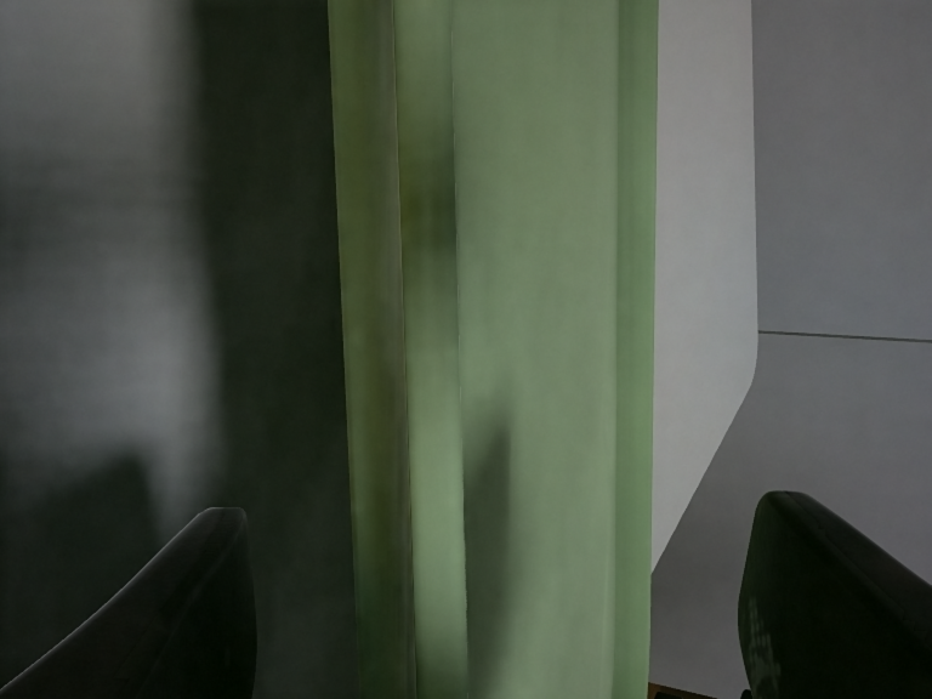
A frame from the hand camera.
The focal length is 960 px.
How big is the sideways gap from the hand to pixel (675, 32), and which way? Right: 86 mm.
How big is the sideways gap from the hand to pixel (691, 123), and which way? Right: 99 mm.
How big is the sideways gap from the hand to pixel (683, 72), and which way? Right: 93 mm.
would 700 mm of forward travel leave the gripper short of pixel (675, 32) No.
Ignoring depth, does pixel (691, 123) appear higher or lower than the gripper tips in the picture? Higher.
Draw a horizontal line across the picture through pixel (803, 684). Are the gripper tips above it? Yes.
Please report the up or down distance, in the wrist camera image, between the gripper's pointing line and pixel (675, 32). Up: 34 mm.
